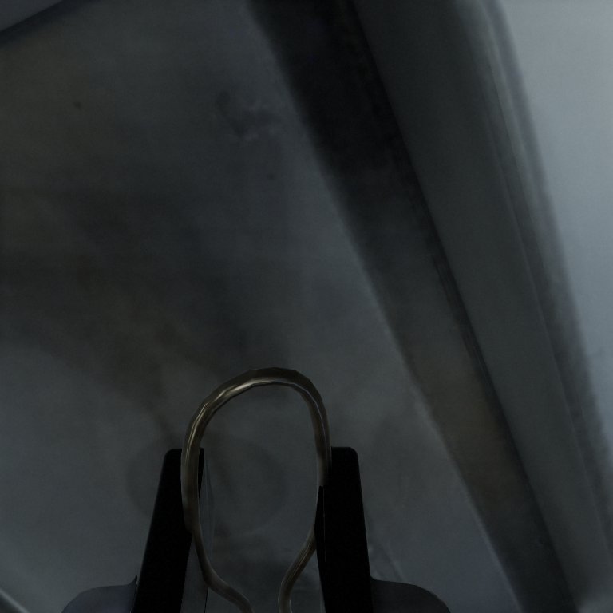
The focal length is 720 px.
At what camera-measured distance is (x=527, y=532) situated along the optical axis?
0.182 meters

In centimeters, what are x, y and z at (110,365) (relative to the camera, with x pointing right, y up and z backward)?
(-4.0, -1.2, -14.8)

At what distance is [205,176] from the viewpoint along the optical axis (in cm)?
12.3

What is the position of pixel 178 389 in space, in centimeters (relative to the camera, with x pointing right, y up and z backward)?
(-2.7, -1.8, -15.2)

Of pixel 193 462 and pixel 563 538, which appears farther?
pixel 563 538

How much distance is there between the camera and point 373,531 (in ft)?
0.596

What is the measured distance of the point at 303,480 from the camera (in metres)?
0.170

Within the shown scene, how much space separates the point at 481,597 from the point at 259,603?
0.061 metres

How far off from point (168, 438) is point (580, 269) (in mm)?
124

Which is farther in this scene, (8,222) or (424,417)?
(424,417)

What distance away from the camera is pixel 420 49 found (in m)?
0.063

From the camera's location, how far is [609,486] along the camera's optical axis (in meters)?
0.067

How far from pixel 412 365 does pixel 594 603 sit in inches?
2.12

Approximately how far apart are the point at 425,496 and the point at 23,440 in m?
0.094

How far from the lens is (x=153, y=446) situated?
0.534ft

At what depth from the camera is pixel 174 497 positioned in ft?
0.392

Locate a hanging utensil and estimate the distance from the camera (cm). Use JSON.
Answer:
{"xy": [190, 488], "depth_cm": 10.6}

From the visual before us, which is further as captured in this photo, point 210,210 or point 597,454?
point 210,210
